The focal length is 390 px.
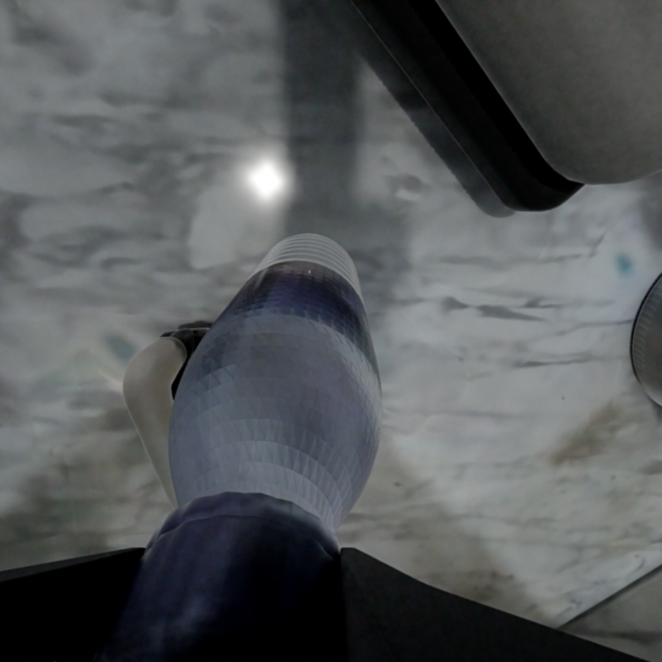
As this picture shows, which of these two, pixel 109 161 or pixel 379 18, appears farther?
pixel 109 161

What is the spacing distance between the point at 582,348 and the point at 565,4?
0.357 m

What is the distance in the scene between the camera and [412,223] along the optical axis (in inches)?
15.02

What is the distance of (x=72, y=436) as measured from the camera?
1.396 feet

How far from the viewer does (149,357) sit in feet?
0.920

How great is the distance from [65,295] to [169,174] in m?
0.156

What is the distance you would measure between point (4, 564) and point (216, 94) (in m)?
0.581

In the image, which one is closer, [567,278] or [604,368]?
[567,278]

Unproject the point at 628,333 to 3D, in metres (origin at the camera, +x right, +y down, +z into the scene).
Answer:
(0.328, 0.003, 0.433)

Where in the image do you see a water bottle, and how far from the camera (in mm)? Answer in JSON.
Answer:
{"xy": [295, 436], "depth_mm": 77}

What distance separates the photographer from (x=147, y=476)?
0.447m

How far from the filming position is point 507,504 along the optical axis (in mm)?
493

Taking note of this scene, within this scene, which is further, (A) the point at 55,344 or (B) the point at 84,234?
(A) the point at 55,344

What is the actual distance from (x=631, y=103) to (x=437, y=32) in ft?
0.398

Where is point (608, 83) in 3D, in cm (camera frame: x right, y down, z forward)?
(12.9, -11.5, 18.2)

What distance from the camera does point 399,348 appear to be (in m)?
0.420

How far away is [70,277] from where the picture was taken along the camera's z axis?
0.376 meters

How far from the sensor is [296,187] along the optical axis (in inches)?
14.35
